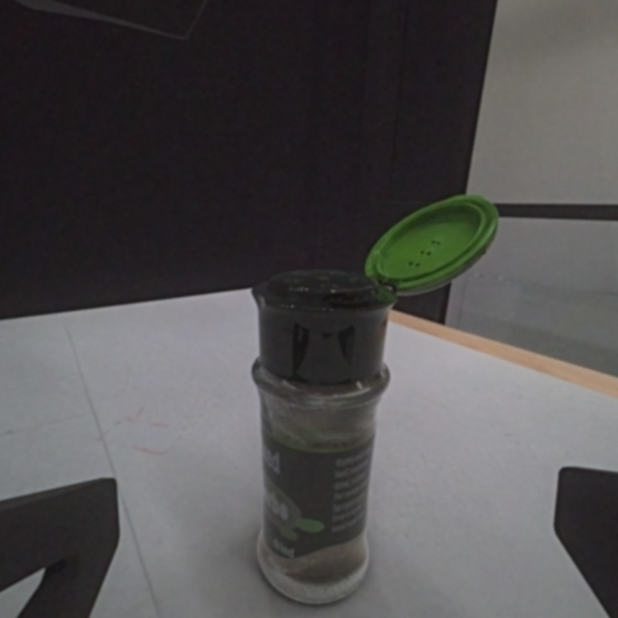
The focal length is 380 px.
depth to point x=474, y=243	10.7 centimeters
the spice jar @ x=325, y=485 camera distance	10.6 centimeters
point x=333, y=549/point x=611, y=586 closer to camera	point x=611, y=586
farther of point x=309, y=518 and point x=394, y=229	point x=394, y=229
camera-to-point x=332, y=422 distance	10.0 centimeters
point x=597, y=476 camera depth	6.7 centimeters
